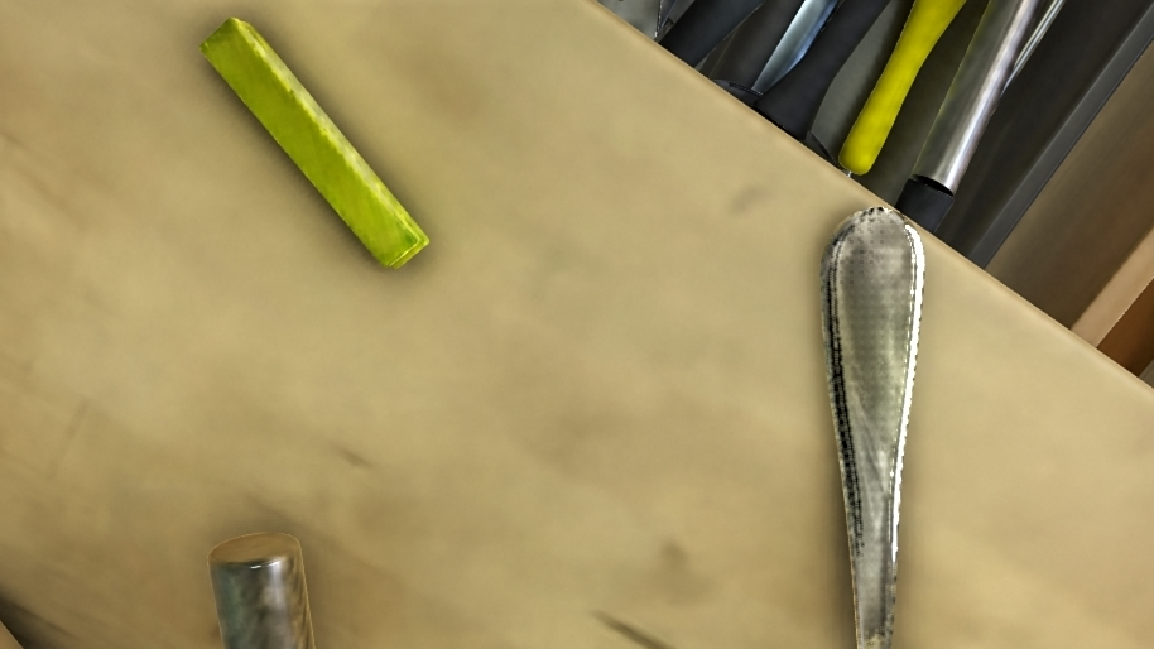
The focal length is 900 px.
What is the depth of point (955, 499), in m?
0.21
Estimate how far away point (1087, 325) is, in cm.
29.5
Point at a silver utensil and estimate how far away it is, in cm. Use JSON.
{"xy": [875, 327], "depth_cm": 19.9}
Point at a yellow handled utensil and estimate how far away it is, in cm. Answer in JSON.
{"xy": [888, 106], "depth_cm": 34.4}
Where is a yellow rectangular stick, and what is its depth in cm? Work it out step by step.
Location: (245, 56)
Edges: (293, 160), (335, 125)
Size in pixels = sqrt((335 - 293)**2 + (160 - 125)**2) = 55 px
True size ~ 1.2 cm
Depth = focal length * true size / size in pixels = 900 * 1.2 / 55 = 19.6 cm
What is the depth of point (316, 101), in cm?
19.1
